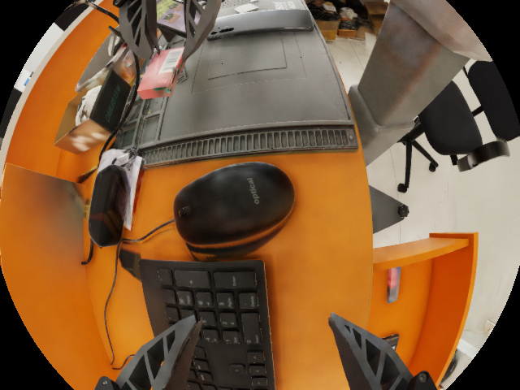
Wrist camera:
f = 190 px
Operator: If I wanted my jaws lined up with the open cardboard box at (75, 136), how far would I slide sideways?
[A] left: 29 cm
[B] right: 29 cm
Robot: [A]
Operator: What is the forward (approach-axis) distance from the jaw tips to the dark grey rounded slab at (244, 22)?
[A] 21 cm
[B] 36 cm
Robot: [A]
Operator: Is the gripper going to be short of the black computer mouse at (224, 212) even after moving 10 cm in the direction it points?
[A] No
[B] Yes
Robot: [A]
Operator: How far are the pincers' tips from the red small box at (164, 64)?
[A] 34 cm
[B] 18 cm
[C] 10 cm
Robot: [B]
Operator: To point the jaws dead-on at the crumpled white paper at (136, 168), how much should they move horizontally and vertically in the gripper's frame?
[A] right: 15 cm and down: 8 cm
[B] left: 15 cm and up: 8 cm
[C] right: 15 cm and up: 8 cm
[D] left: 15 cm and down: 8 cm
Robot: [B]
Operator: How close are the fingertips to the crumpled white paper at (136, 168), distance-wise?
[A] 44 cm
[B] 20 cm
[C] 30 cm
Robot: [B]
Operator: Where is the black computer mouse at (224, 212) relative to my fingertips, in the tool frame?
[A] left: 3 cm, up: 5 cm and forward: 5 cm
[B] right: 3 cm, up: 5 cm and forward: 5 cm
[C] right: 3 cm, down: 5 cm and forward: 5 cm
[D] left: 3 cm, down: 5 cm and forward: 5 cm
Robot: [A]
